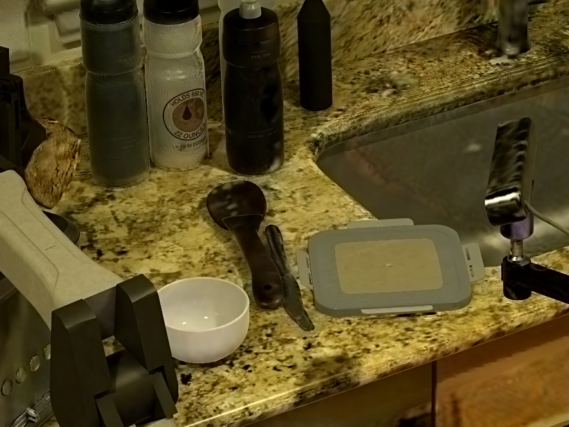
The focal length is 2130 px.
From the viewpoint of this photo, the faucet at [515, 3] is 2.86m away.
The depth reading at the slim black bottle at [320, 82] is 2.74m.
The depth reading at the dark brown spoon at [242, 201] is 2.54m.
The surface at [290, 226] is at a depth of 2.51m.
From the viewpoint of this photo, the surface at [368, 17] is 2.87m away.
